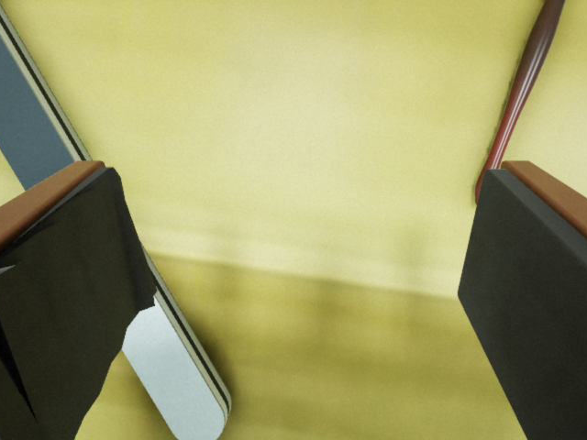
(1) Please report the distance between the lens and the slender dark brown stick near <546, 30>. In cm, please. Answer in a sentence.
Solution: The slender dark brown stick near <546, 30> is at a depth of 12.7 centimeters.
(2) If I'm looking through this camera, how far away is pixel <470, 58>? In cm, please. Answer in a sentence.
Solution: Pixel <470, 58> appears at a camera distance of 13.6 centimeters.
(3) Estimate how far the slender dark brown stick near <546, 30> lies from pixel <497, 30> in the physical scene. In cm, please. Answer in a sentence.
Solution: The segment joining pixel <497, 30> and the slender dark brown stick near <546, 30> has a length of 1.5 centimeters.
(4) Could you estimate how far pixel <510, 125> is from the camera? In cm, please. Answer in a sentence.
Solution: Pixel <510, 125> lies at roughly 13.1 centimeters from the camera.
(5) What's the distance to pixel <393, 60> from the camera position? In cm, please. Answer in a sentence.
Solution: The z-distance from the camera to pixel <393, 60> is 13.7 centimeters.
